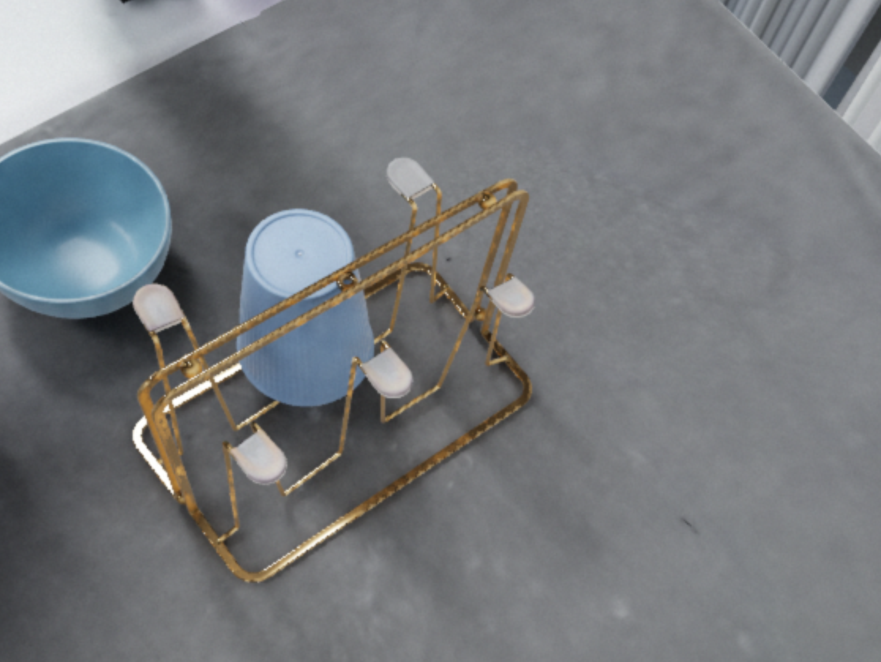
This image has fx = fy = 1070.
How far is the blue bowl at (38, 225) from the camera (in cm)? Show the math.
Physical span ~ 12.2 cm
Edge pixels: (1, 293), (137, 158)
Span in pixels = sqrt((137 - 1)**2 + (293 - 158)**2) = 192 px
Distance from the camera = focal length * physical span / span in pixels = 1070 * 12.2 / 192 = 68.0 cm
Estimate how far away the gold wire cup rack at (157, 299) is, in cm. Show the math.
Physical span ~ 25.2 cm
Edge pixels: (151, 469), (524, 216)
Span in pixels = sqrt((524 - 151)**2 + (469 - 216)**2) = 451 px
Distance from the camera = focal length * physical span / span in pixels = 1070 * 25.2 / 451 = 59.8 cm
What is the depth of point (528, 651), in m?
0.67
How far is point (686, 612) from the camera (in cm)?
69.3
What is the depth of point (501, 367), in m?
0.74
